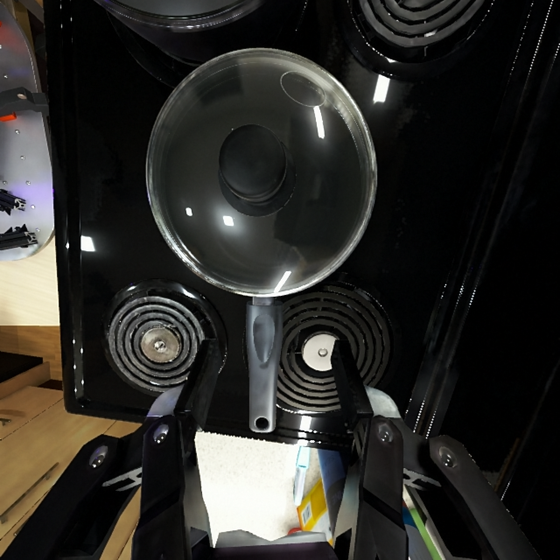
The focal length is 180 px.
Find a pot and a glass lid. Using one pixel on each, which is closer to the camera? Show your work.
Pot: at (264, 373), depth ~ 18.3 cm
Glass lid: at (263, 220), depth ~ 14.1 cm
Compare the depths: 14.1 < 18.3
Closer to the camera: glass lid
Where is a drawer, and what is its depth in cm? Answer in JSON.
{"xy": [38, 402], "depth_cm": 110.9}
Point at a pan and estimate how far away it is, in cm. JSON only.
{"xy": [242, 37], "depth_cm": 16.7}
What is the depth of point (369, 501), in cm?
5.2
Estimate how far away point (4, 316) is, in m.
0.377
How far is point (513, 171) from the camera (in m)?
0.213
